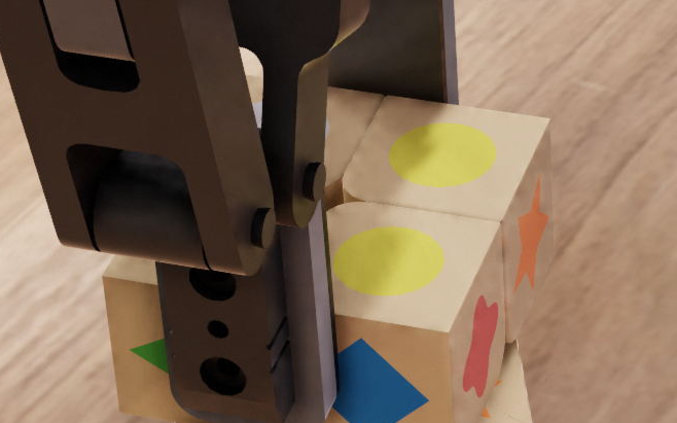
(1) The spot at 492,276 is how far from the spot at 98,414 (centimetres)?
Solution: 9.1
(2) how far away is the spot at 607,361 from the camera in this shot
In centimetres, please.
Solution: 55.4
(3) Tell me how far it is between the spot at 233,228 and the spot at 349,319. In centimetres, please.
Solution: 5.2
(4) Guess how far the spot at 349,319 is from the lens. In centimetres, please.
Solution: 47.2
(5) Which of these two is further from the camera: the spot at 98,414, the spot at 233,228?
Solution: spot at 98,414
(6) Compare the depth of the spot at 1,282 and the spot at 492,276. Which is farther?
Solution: spot at 1,282
